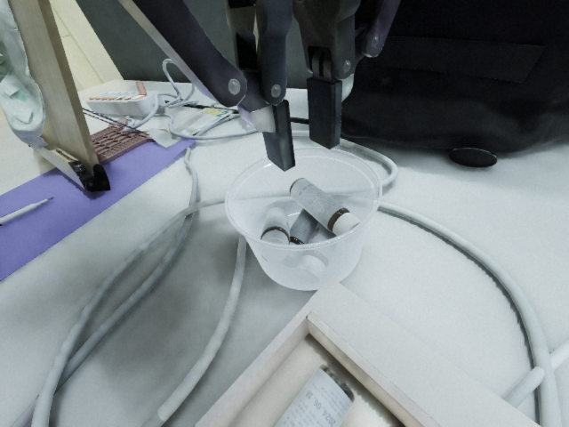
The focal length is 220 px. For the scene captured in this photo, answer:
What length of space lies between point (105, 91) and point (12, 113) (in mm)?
760

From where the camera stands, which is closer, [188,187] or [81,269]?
[81,269]

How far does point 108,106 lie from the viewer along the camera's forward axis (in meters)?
0.631

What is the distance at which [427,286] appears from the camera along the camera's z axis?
174 mm

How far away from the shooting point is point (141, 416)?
14.4 centimetres

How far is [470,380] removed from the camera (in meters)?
0.108

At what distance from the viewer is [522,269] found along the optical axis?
0.562ft

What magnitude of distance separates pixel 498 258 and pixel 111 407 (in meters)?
0.308

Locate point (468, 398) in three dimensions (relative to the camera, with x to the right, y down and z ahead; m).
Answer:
(0.086, 0.086, 0.103)

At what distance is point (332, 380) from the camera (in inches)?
4.68

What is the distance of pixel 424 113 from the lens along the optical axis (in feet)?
0.871

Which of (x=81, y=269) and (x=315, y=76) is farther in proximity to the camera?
(x=81, y=269)

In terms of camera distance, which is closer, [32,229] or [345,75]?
[345,75]

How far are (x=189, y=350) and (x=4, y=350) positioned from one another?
17.0cm

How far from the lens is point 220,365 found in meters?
0.157

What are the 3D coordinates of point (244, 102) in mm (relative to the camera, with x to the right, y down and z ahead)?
(-18, -48, 97)

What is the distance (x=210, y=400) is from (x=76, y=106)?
1.238ft
